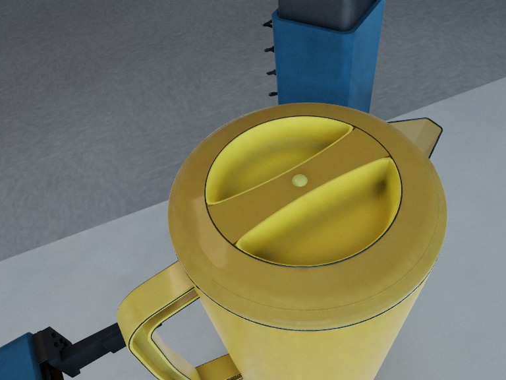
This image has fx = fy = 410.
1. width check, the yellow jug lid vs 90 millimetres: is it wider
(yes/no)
yes
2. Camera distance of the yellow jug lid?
223 millimetres
